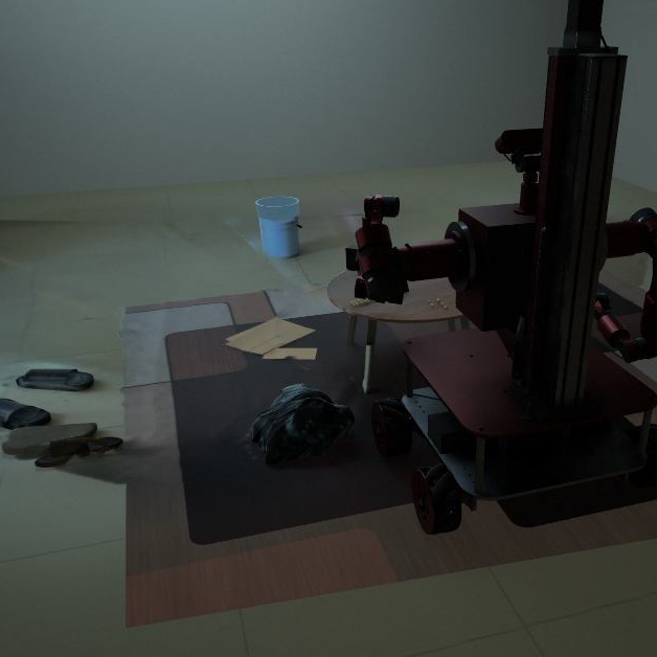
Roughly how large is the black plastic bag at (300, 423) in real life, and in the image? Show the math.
Real span ≈ 27.3 cm
Edge pixels: (265, 455), (329, 397)
Span in pixels = √((329 − 265)² + (455 − 397)²) = 86 px
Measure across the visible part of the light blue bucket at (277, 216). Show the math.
Real span ≈ 35.8 cm
Edge pixels: (276, 196), (284, 260)
Span in pixels = √((284 − 276)² + (260 − 196)²) = 64 px
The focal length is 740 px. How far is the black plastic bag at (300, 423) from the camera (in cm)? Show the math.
Depth = focal length × real span ÷ span in pixels = 740 × 27.3 ÷ 86 = 234.9 cm
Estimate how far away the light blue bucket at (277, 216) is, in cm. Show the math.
Depth = focal length × real span ÷ span in pixels = 740 × 35.8 ÷ 64 = 413.9 cm
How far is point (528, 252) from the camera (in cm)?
180.8
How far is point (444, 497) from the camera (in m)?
1.871
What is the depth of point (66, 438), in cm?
223.6
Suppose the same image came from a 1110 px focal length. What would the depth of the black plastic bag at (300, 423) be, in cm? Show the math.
Depth = focal length × real span ÷ span in pixels = 1110 × 27.3 ÷ 86 = 352.4 cm
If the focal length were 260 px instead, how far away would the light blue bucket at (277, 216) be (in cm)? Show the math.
Depth = focal length × real span ÷ span in pixels = 260 × 35.8 ÷ 64 = 145.4 cm
